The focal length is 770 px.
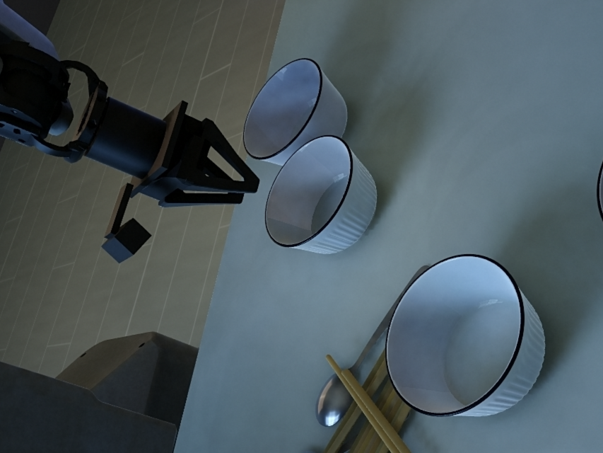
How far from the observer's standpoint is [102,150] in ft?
2.199

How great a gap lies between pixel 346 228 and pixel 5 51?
321 mm

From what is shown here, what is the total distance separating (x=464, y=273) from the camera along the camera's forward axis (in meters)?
0.549

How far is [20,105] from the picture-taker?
0.628 meters

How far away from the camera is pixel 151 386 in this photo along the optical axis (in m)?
1.147

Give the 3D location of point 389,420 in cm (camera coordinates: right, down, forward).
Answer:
(6.7, 14.8, 59.0)

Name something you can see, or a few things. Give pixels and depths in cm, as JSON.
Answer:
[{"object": "white bowl", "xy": [317, 214], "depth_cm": 76.4}, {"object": "wooden chopstick", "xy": [353, 382], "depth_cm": 62.2}]

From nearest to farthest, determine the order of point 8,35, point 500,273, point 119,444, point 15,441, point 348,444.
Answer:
point 500,273
point 348,444
point 8,35
point 15,441
point 119,444

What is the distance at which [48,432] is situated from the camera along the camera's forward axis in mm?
858

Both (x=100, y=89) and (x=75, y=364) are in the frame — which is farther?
(x=75, y=364)

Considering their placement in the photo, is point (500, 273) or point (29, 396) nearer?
point (500, 273)

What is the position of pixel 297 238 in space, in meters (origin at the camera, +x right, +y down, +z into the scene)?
(-0.003, 0.011, 0.737)

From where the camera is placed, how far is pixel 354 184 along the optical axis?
671mm

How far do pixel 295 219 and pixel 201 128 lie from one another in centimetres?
12.8

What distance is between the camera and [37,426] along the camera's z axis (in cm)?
85.1

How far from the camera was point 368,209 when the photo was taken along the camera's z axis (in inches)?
27.25

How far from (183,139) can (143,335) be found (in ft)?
1.912

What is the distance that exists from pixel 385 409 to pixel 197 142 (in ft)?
0.927
